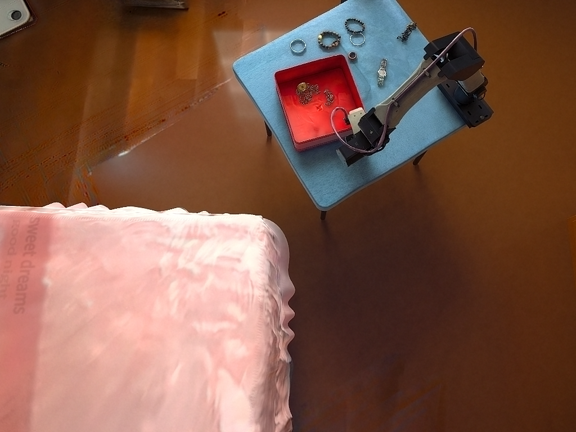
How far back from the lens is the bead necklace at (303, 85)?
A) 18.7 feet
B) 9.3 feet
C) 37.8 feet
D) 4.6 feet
D
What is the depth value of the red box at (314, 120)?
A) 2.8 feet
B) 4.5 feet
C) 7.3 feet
B
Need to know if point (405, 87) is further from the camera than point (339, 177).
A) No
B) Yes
A
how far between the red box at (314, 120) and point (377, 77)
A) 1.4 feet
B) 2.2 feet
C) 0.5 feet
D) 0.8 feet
D
